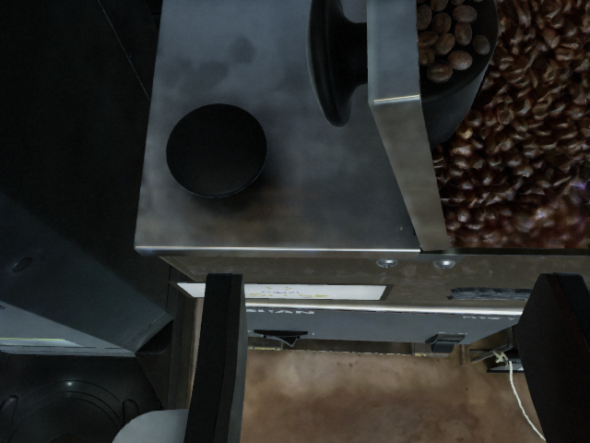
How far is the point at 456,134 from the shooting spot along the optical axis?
0.289 metres

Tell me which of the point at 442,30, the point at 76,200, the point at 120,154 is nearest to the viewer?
the point at 442,30

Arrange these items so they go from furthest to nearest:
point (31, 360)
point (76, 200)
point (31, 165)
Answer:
point (31, 360) > point (76, 200) > point (31, 165)

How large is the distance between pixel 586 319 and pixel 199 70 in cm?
18.7

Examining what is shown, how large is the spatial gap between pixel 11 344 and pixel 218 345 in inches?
20.47

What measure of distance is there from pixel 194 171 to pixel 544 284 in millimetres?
133

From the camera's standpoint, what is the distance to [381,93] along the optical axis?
113 mm

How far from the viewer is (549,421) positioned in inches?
4.10

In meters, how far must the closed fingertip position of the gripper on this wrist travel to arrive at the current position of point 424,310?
0.247

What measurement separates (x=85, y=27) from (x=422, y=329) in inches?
12.13

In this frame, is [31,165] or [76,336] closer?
[31,165]

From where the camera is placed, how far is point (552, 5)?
0.284 meters

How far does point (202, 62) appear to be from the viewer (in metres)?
0.243

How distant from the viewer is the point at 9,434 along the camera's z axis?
59.1 centimetres

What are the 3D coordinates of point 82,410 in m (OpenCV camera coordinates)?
(-0.221, 0.196, 0.597)

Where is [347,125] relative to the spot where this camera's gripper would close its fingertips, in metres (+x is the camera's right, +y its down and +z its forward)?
(0.002, -0.050, 0.112)

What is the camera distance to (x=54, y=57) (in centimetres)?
31.6

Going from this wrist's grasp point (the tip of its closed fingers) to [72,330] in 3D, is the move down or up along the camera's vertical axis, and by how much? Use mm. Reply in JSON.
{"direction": "down", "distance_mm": 72}

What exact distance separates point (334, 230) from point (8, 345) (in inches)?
17.92

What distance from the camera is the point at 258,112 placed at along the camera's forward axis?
234 mm

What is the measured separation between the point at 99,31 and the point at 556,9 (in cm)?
27.6

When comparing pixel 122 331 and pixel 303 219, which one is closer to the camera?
pixel 303 219

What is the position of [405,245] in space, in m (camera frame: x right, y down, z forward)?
(0.041, 0.009, 0.213)

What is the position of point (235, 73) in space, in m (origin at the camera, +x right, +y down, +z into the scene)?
(-0.025, -0.062, 0.240)

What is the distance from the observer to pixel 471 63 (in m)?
0.249

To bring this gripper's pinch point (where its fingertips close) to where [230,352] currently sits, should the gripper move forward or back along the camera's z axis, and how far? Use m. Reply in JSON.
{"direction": "back", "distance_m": 0.024}

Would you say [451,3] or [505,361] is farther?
[505,361]
